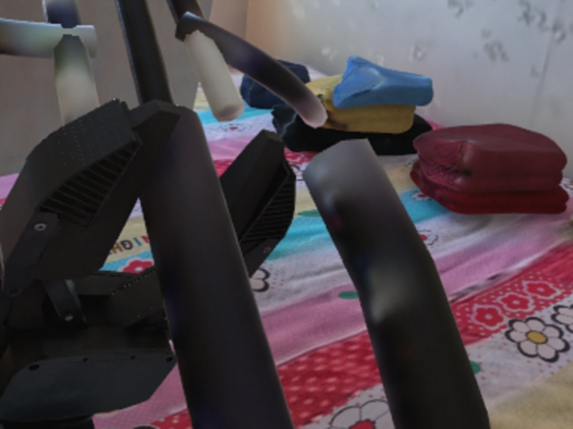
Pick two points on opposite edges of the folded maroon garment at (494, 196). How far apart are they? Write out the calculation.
Physical size ~ 30.1 cm
Endpoints: (414, 182), (565, 209)
Size in pixels = sqrt((565 - 414)**2 + (209 - 182)**2) = 153 px
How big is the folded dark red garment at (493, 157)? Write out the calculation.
Physical size ~ 28.1 cm
Endpoints: (418, 161), (565, 154)
Size in pixels = sqrt((565 - 418)**2 + (161 - 154)**2) = 147 px
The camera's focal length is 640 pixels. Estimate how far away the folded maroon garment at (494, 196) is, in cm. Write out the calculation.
Distance = focal length * physical size / size in pixels = 640 * 30.1 / 153 = 125.9 cm
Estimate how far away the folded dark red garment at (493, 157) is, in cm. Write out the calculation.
Distance = focal length * physical size / size in pixels = 640 * 28.1 / 147 = 122.3 cm
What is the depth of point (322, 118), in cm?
41.5
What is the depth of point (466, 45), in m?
1.610
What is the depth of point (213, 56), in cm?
32.0
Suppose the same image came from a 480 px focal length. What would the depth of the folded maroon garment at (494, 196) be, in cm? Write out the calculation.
Distance = focal length * physical size / size in pixels = 480 * 30.1 / 153 = 94.4 cm
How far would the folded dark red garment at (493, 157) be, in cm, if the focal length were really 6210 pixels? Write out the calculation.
Distance = focal length * physical size / size in pixels = 6210 * 28.1 / 147 = 1187.1 cm
